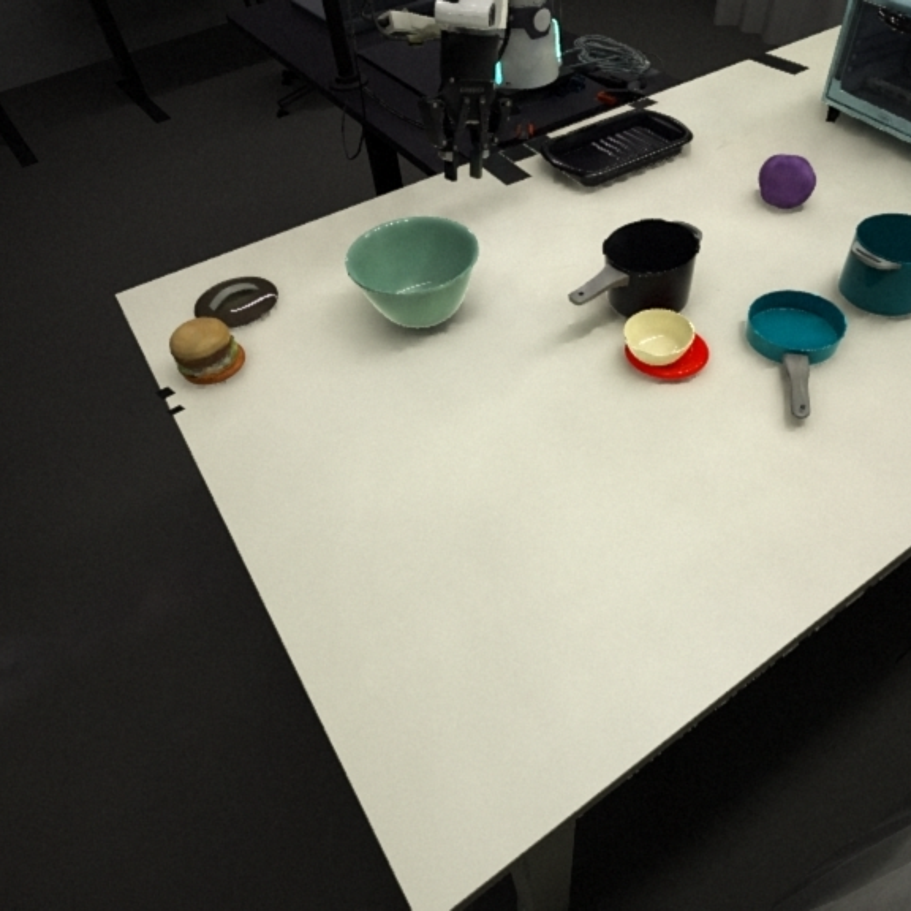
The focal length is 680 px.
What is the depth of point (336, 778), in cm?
126.8
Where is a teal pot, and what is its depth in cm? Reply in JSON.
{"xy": [900, 285], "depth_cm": 81.3}
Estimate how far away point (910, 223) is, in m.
0.861
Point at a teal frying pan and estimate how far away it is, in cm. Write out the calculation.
Pixel: (791, 332)
Opposite edges: (745, 328), (820, 362)
Size in pixels = sqrt((820 - 745)^2 + (362 - 328)^2) = 82 px
True size ≈ 9.6 cm
Depth = focal length * true size / size in pixels = 680 * 9.6 / 82 = 79.6 cm
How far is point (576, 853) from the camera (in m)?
1.168
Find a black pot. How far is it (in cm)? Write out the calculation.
Pixel: (657, 247)
Opposite edges: (624, 316), (645, 218)
Size in pixels = sqrt((645 - 624)^2 + (316 - 218)^2) = 100 px
True size ≈ 13.1 cm
Depth = focal length * true size / size in pixels = 680 * 13.1 / 100 = 89.1 cm
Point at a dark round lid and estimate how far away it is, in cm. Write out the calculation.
Pixel: (230, 302)
Opposite edges: (194, 310), (278, 294)
Size in pixels = sqrt((278 - 194)^2 + (310 - 294)^2) = 86 px
True size ≈ 11.3 cm
Depth = focal length * true size / size in pixels = 680 * 11.3 / 86 = 89.3 cm
